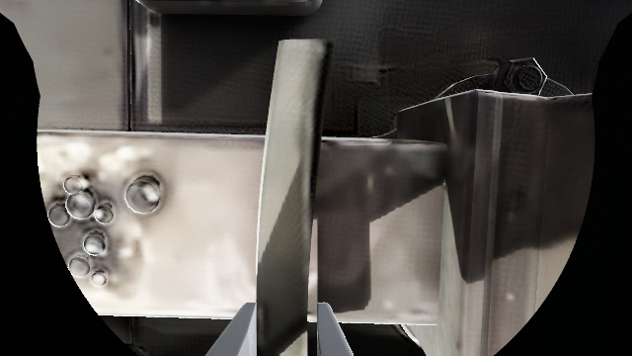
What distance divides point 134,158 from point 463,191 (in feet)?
0.32

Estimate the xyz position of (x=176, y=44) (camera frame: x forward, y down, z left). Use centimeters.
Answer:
(24.2, -6.5, 6.8)

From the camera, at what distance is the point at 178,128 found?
9.65 inches

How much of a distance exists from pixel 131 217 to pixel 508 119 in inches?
4.52

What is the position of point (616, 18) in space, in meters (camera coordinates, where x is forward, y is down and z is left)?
(0.241, -0.078, -0.147)

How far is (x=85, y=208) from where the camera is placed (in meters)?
0.15

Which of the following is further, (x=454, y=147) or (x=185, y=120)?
(x=185, y=120)

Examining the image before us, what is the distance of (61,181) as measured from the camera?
0.503ft

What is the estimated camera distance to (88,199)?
0.15 m

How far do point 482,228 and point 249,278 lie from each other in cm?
7.3

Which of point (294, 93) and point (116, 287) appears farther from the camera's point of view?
point (116, 287)

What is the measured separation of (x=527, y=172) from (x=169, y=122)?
173 millimetres

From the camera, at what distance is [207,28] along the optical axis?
0.24 metres

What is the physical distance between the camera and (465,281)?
13.6 cm

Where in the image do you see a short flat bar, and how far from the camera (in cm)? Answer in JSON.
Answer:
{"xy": [291, 145], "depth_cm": 13.1}

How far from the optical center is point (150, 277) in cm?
15.7

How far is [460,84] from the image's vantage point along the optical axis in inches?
9.17

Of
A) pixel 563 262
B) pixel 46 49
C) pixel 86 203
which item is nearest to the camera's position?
pixel 563 262
